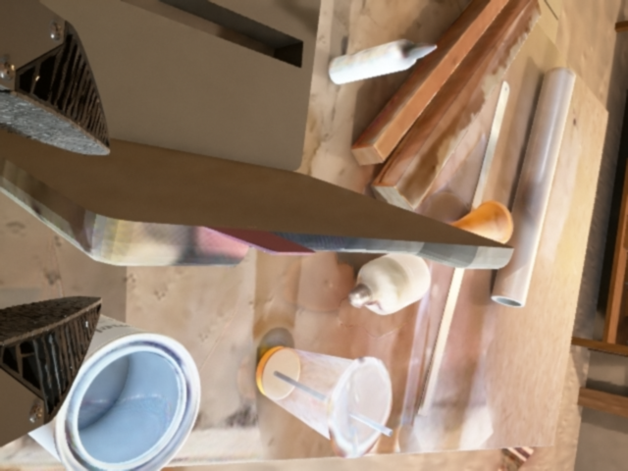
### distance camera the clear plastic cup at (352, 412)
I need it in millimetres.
531 millimetres

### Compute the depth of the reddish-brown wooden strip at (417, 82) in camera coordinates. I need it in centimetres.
77.3 centimetres

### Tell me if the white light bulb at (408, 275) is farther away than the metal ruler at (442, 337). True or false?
false

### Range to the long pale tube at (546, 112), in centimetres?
109.5 centimetres

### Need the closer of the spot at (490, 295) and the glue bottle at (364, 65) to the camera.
the glue bottle at (364, 65)

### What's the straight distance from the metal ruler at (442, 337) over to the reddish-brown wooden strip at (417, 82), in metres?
0.415 metres

